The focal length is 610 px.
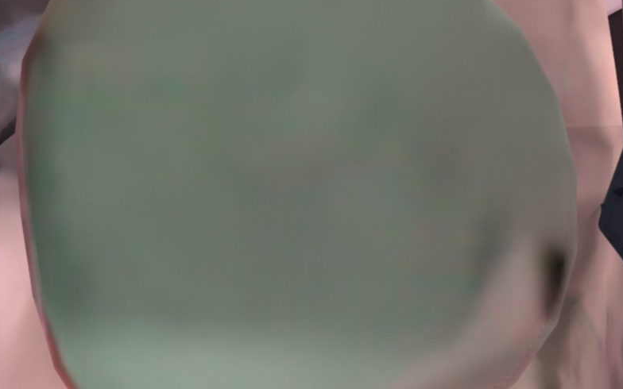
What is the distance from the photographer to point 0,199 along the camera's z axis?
0.12 meters

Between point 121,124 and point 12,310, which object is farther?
point 12,310

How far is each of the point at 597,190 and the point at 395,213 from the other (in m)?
0.05

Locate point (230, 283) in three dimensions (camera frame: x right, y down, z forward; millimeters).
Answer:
(-9, 10, 68)

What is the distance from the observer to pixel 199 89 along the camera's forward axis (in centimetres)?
6.8

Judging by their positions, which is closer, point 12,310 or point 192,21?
point 192,21

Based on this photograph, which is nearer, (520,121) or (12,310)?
(520,121)

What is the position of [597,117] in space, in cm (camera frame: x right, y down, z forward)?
(4.6, -1.2, 10.1)

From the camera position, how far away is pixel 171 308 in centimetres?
6.8

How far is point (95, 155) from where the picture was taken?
6.7cm

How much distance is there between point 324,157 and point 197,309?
2.2 centimetres

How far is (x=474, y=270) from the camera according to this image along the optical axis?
2.73 inches

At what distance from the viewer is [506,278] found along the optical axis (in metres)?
0.07

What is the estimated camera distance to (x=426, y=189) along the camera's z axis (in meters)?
0.07

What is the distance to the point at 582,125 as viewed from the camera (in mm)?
102

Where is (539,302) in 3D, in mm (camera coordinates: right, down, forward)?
(25, 12, 70)

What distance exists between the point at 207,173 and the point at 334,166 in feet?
0.05

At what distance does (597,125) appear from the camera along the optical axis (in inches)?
3.99
